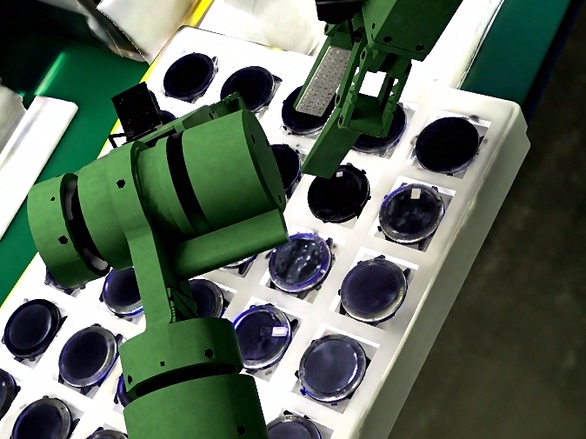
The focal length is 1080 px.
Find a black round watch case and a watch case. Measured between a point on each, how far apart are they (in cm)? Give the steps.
Black round watch case: at (349, 193), depth ≈ 83.5 cm
Watch case: at (402, 214), depth ≈ 80.8 cm
Difference across the image ≈ 4.3 cm
Depth difference = 83.5 − 80.8 = 2.7 cm
Straight-line distance = √(difference across the image² + depth difference²) = √(4.3² + 2.7²) = 5.1 cm
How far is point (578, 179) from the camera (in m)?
1.70
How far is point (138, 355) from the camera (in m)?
0.49
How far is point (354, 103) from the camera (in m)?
0.72
